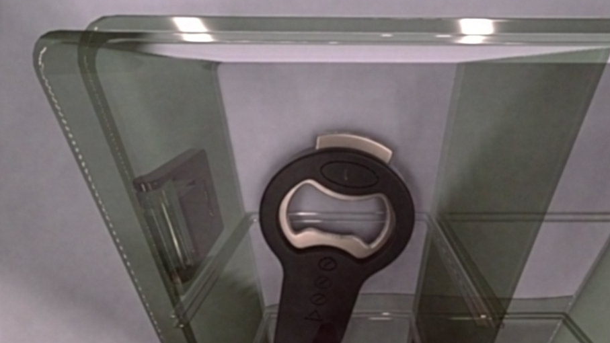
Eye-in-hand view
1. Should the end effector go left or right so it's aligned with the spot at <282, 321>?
Left.
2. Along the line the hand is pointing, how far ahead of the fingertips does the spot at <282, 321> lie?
Approx. 0.006 meters.
